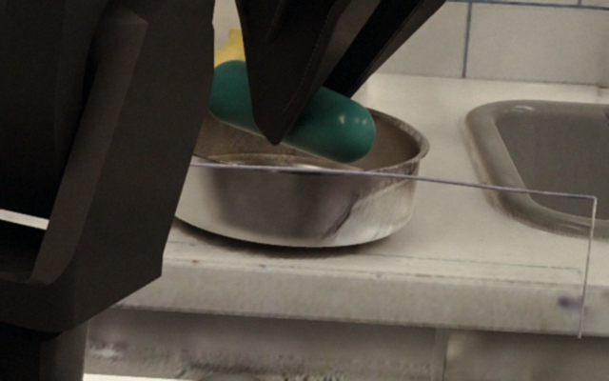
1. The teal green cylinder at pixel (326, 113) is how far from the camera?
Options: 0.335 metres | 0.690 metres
0.690 metres
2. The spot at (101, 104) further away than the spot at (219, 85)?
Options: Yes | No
No
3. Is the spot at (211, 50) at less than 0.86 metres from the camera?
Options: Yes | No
Yes
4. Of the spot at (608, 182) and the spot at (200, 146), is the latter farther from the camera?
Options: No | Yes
No
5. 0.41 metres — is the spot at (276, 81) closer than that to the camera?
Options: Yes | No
No
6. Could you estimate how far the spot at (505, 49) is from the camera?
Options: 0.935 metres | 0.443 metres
0.935 metres
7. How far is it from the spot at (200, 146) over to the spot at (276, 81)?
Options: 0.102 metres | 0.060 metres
0.060 metres
